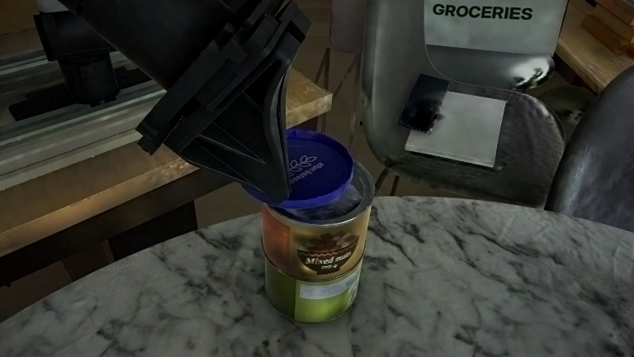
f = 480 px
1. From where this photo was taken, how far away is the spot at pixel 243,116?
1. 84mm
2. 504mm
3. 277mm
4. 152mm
3.
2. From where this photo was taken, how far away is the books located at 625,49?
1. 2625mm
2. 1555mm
2.
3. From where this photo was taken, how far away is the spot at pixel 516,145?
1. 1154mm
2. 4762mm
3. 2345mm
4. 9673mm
1.
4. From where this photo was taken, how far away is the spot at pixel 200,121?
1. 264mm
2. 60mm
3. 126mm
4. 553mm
1.
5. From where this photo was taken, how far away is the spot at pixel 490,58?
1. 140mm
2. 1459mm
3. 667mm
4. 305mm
2.
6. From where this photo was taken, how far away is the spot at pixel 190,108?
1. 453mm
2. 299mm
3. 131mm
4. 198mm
2.
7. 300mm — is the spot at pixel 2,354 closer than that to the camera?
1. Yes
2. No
2.
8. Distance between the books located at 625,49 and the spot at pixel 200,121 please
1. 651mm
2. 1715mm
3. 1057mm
2.
